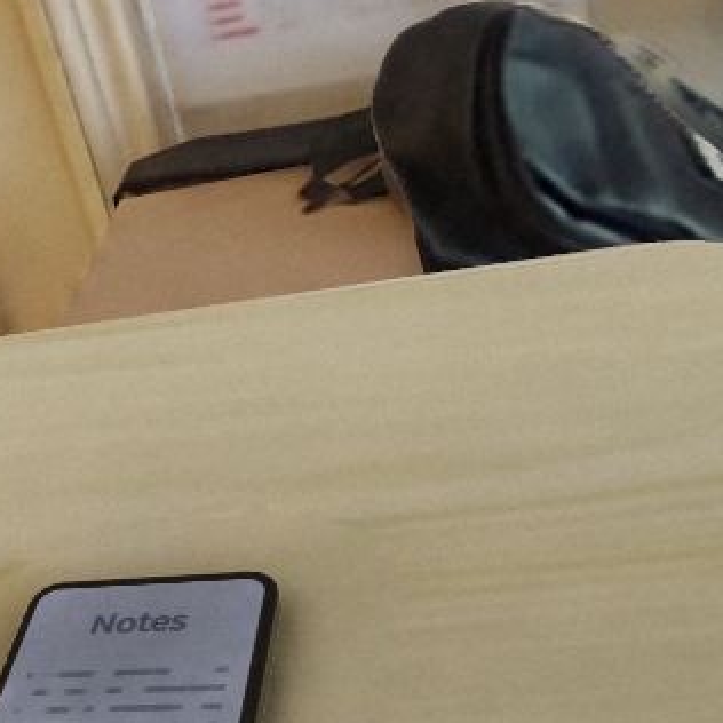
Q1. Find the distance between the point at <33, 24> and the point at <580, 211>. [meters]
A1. 0.470 metres

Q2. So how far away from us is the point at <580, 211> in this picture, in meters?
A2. 0.621 metres

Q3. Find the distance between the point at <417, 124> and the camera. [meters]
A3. 0.666 metres

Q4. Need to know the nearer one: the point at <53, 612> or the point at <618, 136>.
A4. The point at <53, 612>

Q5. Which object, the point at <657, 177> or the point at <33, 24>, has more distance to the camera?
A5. The point at <33, 24>

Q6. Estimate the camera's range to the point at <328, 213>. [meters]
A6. 0.706 metres

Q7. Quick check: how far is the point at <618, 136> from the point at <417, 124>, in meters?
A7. 0.108 metres

